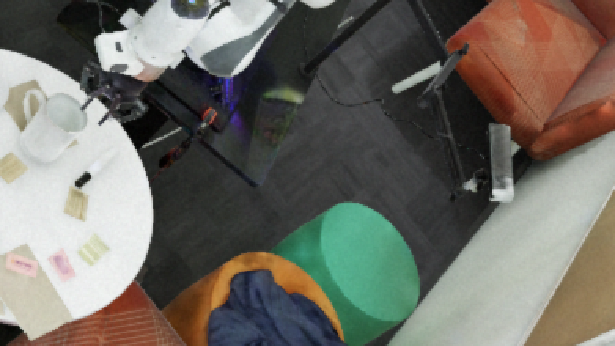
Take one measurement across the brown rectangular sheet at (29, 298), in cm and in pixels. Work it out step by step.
Real span: about 16.3 cm
Endpoints: (1, 254), (49, 331)
Span in the image = sqrt((49 - 1)^2 + (331 - 254)^2) = 91 px
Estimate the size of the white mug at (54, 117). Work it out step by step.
Real span: about 14.0 cm
Endpoints: (51, 161), (57, 92)
Span in the image = sqrt((57 - 51)^2 + (161 - 92)^2) = 69 px
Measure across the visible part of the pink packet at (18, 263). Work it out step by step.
Real span: about 5.7 cm
Endpoints: (6, 259), (36, 269)
Span in the image = sqrt((36 - 6)^2 + (269 - 259)^2) = 32 px
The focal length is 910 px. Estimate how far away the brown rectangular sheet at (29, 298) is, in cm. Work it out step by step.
Distance = focal length * real span / span in the image = 910 * 16.3 / 91 = 163.0 cm
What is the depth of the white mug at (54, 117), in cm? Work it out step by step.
Distance = focal length * real span / span in the image = 910 * 14.0 / 69 = 184.6 cm
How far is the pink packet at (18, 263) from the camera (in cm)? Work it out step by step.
Distance = focal length * real span / span in the image = 910 * 5.7 / 32 = 162.1 cm
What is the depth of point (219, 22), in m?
1.544
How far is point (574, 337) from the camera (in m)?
1.871
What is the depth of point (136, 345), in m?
2.042
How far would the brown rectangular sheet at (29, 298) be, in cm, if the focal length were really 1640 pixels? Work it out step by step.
Distance = focal length * real span / span in the image = 1640 * 16.3 / 91 = 293.8 cm
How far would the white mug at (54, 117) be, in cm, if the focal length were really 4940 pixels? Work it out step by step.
Distance = focal length * real span / span in the image = 4940 * 14.0 / 69 = 1002.3 cm
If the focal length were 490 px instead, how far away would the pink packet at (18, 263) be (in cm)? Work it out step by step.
Distance = focal length * real span / span in the image = 490 * 5.7 / 32 = 87.3 cm
